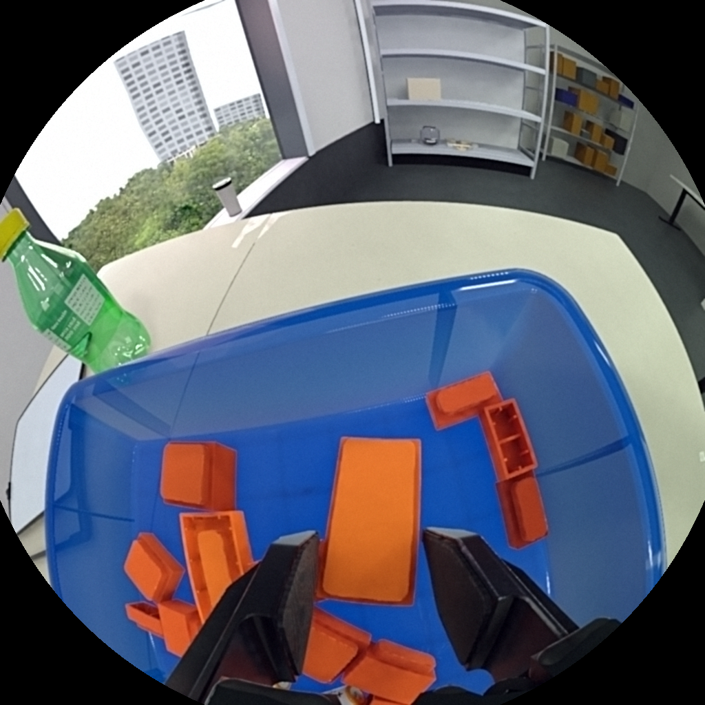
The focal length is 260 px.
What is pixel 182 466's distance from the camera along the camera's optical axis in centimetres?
9.2

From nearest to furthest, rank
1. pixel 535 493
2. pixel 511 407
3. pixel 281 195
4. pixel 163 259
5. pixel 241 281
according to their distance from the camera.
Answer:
pixel 535 493 < pixel 511 407 < pixel 241 281 < pixel 163 259 < pixel 281 195

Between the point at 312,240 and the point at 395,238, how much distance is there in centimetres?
6.9

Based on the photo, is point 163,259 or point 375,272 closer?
point 375,272

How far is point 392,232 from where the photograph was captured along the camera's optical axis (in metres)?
0.196

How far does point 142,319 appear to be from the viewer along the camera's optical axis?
197 millimetres

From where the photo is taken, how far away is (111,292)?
252 millimetres

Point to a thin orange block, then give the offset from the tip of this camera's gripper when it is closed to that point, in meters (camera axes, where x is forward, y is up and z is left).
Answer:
(522,501), offset (-0.002, 0.008, -0.058)

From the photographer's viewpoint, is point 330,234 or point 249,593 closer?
point 249,593

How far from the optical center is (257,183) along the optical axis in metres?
1.197

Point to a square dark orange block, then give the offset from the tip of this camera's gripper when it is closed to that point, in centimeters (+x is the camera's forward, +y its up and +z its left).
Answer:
(202, 474), offset (1.3, 1.3, 6.9)

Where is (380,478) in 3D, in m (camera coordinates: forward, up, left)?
(0.083, -0.043, -0.010)

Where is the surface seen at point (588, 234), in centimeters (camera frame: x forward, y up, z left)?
(17.5, 12.2, -24.4)

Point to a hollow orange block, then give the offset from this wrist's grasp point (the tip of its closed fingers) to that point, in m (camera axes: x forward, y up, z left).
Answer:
[498,438], offset (0.020, 0.028, -0.056)

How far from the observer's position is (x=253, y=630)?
0.024 meters

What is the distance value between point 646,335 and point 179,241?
19.52 inches

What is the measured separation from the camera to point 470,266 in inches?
6.48

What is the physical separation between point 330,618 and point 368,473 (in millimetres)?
70

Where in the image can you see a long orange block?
[390,490]

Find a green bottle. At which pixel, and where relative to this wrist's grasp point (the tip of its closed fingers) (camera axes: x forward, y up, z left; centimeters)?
(73, 292), offset (1.3, 10.0, 17.2)

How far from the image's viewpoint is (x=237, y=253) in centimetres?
21.7
